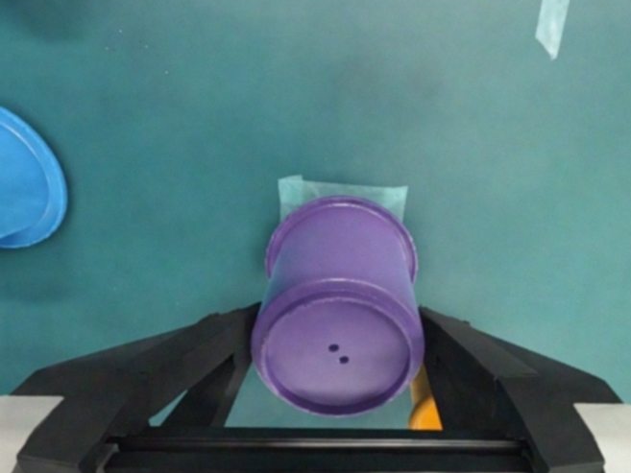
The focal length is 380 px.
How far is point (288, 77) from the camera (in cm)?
17.4
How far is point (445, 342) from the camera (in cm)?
12.1
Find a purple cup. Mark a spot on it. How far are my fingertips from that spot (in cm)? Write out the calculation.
Where the fingertips would meet: pixel (341, 313), depth ≈ 16.0 cm
Purple cup: pixel (342, 267), depth ≈ 12.5 cm
Forward = object depth − fingertip depth = 12.5 − 16.0 = -3.5 cm
Right of the fingertips ≈ 0.3 cm
Down from the fingertips ≈ -2.1 cm
Total distance = √(forward² + right² + down²) = √((-3.5)² + 0.3² + (-2.1)²) = 4.1 cm
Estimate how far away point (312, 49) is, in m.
0.17
